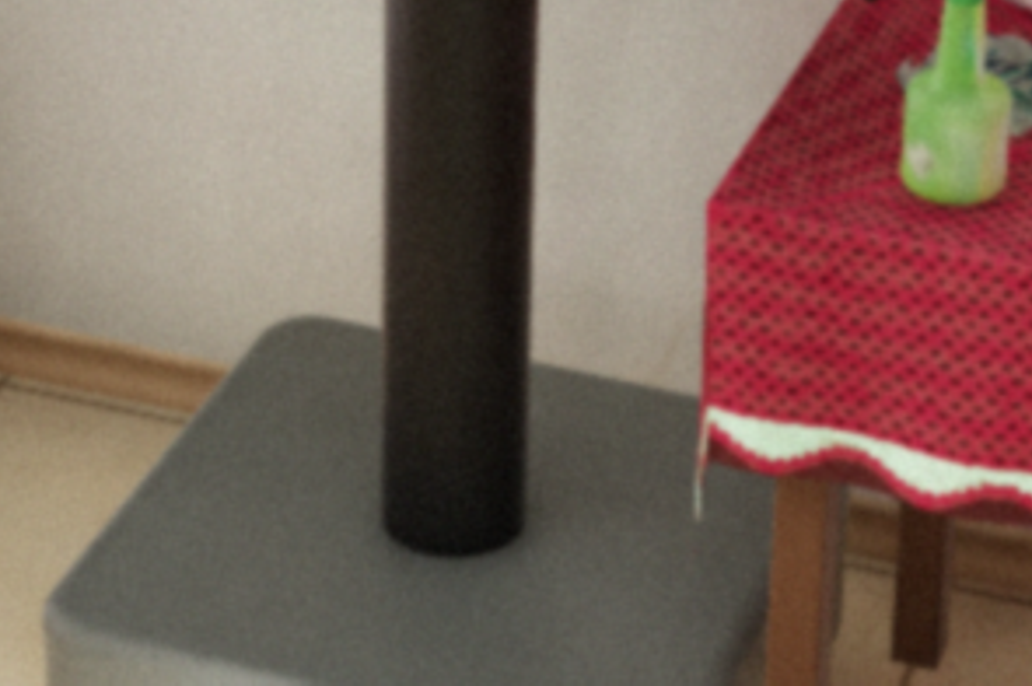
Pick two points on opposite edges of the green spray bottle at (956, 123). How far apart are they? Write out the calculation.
Real span ≈ 16.0 cm
Endpoints: (956, 4), (956, 202)
Span in the image = 202 - 4 = 198 px
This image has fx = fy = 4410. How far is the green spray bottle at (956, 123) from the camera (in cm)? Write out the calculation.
Depth = focal length * real span / span in the image = 4410 * 16.0 / 198 = 356.4 cm
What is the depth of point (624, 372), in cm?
433.8
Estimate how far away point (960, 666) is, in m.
4.16
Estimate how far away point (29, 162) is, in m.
4.49
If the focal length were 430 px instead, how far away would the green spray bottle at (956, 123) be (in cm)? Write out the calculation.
Depth = focal length * real span / span in the image = 430 * 16.0 / 198 = 34.7 cm
